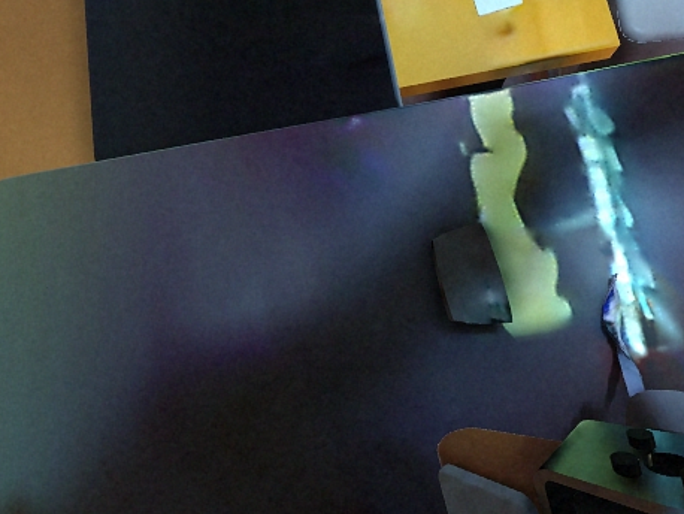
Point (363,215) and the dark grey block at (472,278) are 6.1 cm apart.
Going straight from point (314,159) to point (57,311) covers 15.5 cm.
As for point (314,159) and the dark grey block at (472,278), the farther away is point (314,159).
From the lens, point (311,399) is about 14.1 cm away.
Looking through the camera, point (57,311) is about 17.6 cm away.
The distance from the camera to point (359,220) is 15.6 cm.
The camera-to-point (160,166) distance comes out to 18.4 cm.
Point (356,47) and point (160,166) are 19.5 cm apart.
